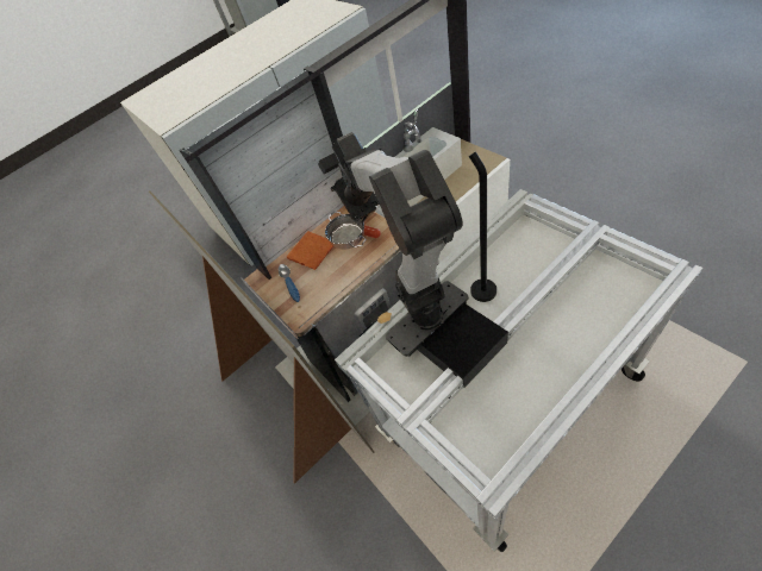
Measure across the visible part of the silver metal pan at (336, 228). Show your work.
Actual size ≈ 9.8 cm
Edges: (325, 230), (364, 230)
Apparent size = 364 − 325 = 39 px
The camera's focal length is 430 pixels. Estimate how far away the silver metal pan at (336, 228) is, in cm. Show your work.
Depth = focal length × actual size ÷ apparent size = 430 × 9.8 ÷ 39 = 108.1 cm
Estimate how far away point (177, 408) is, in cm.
157.6
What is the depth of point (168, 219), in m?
2.277
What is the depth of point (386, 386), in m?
0.894
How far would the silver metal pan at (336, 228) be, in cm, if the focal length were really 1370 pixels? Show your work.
Depth = focal length × actual size ÷ apparent size = 1370 × 9.8 ÷ 39 = 344.3 cm
